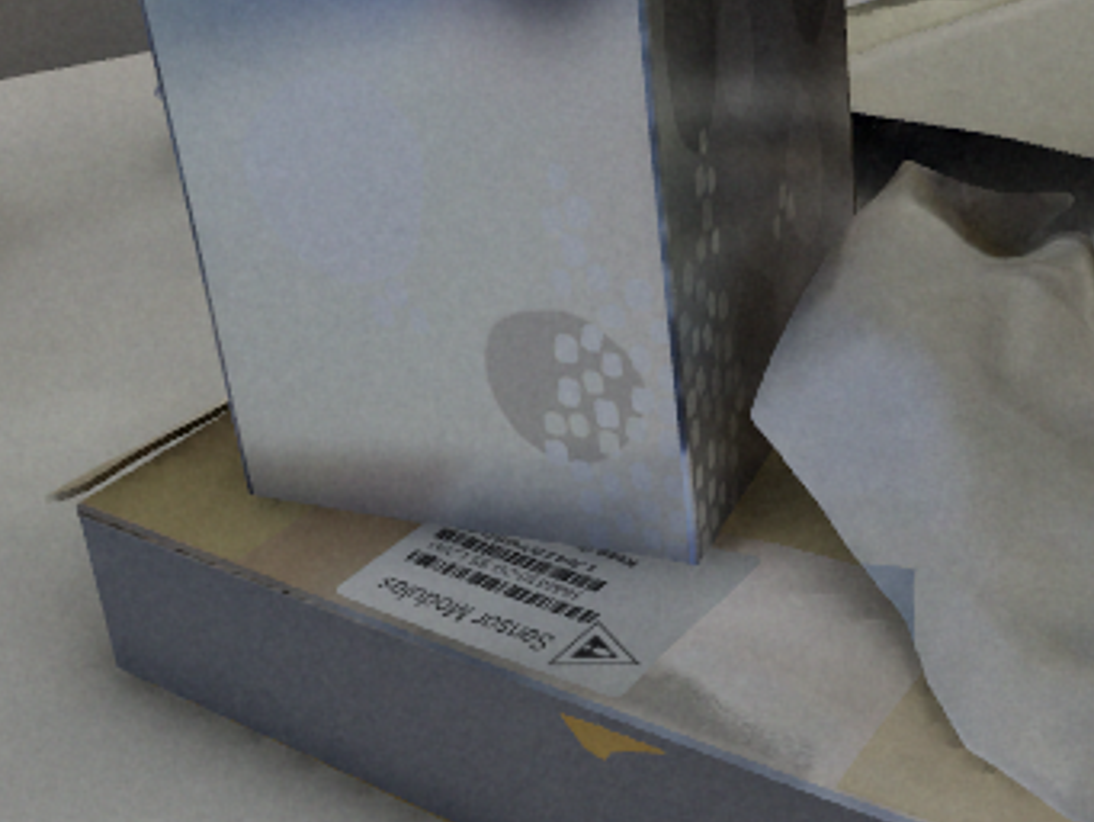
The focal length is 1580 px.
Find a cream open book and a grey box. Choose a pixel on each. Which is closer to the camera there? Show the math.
Cream open book: at (1092, 43), depth ≈ 66.8 cm
Grey box: at (518, 165), depth ≈ 28.6 cm
Comparison: 28.6 < 66.8
Closer: grey box
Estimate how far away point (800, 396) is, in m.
0.303
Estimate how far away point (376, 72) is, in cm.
29.2
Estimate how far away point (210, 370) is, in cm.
55.7
